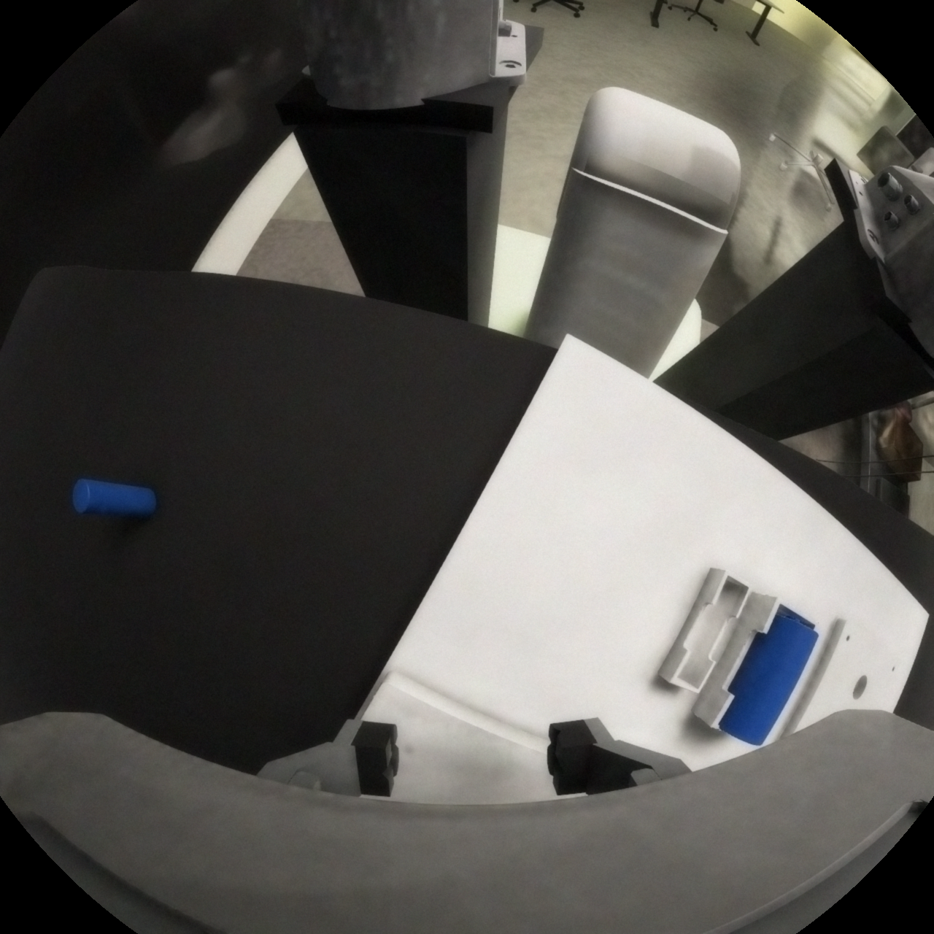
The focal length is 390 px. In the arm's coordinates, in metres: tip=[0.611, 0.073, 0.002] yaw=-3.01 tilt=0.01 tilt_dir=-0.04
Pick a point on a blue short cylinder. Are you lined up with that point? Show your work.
Blue short cylinder: at (114, 498)
Spot straight below the gripper: (472, 681)
Error right in the picture: about -0.168 m
Error up in the picture: about 0.073 m
Picture right, in the arm's axes = (cos(yaw), sin(yaw)) = (cos(-3.01), sin(-3.01)) = (-0.991, -0.131)
Picture up, in the arm's axes = (-sin(yaw), cos(yaw)) = (0.131, -0.991)
Move = error right * picture right + error up * picture up = -0.168 * (-0.991, -0.131) + 0.073 * (0.131, -0.991) = (0.176, -0.050) m
New position = tip + move = (0.611, 0.073) + (0.176, -0.050) = (0.787, 0.023) m
Length of the move = sqrt(0.176^2 + (-0.050)^2) = 0.183 m
Lined up (within 0.02 m)? 0.183 >= 0.02, so no
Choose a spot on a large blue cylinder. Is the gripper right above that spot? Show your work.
Large blue cylinder: at (757, 681)
Spot straight below the gripper: (472, 681)
Error right in the picture: about 0.125 m
Error up in the picture: about -0.007 m
Picture right, in the arm's axes = (cos(yaw), sin(yaw)) = (cos(-3.01), sin(-3.01)) = (-0.991, -0.131)
Picture up, in the arm's axes = (-sin(yaw), cos(yaw)) = (0.131, -0.991)
Move = error right * picture right + error up * picture up = 0.125 * (-0.991, -0.131) + (-0.007) * (0.131, -0.991) = (-0.125, -0.009) m
New position = tip + move = (0.611, 0.073) + (-0.125, -0.009) = (0.486, 0.064) m
Length of the move = sqrt((-0.125)^2 + (-0.009)^2) = 0.125 m
Lined up (within 0.02 m)? 0.125 >= 0.02, so no
